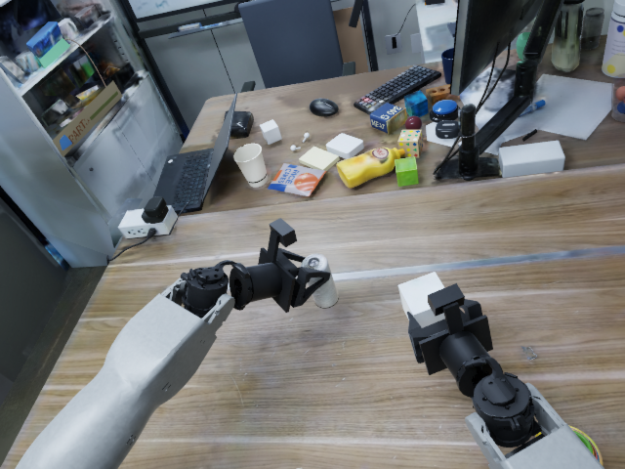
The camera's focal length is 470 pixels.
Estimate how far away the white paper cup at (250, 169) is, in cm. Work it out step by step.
Physical size ≈ 12.8 cm
Opposite edges: (245, 144), (254, 187)
Apparent size = √((254 − 245)² + (187 − 144)²) = 44 px
Distance = focal length × physical size / apparent size = 470 × 12.8 / 44 = 136.7 cm
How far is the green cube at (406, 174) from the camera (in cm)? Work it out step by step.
Physical size ≈ 7.3 cm
Opposite edges: (404, 158), (408, 185)
Apparent size = √((408 − 404)² + (185 − 158)²) = 27 px
Distance = focal length × physical size / apparent size = 470 × 7.3 / 27 = 127.1 cm
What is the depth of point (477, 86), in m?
1.51
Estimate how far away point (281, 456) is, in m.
0.80
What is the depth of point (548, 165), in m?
1.15
